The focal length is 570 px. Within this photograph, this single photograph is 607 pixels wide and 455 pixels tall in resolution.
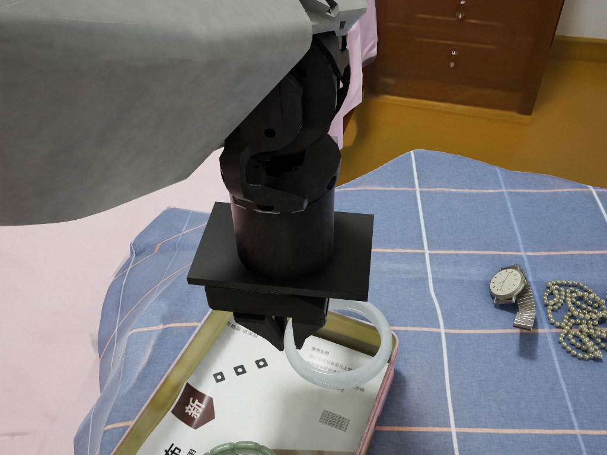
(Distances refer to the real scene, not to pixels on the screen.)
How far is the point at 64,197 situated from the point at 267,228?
0.129m

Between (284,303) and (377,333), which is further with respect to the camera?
(377,333)

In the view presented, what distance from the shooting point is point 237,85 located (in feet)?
0.576

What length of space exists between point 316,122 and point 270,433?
0.278 m

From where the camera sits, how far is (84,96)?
0.136 meters

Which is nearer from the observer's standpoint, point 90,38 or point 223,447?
point 90,38

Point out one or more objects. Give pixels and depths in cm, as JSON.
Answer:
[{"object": "silver metal watch", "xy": [500, 286], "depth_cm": 51.6}, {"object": "pink tin box", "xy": [217, 319], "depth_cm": 47.9}, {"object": "bead necklace", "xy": [588, 316], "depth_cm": 49.6}, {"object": "pale jade bangle", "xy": [384, 327], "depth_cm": 39.6}]

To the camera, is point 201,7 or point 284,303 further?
point 284,303

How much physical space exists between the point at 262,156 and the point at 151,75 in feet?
0.378

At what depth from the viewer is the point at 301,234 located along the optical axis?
0.971ft

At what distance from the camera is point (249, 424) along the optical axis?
437 mm

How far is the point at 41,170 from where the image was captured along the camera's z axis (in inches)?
6.12

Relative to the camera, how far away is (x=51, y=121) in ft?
0.454

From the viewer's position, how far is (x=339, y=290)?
1.028 feet

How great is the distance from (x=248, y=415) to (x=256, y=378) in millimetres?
32

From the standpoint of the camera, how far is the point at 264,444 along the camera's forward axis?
16.77 inches

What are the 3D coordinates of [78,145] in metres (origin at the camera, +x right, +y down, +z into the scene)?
(-0.060, -0.022, 0.153)

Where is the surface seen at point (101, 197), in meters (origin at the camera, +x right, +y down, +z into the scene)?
(-0.068, -0.010, 0.191)
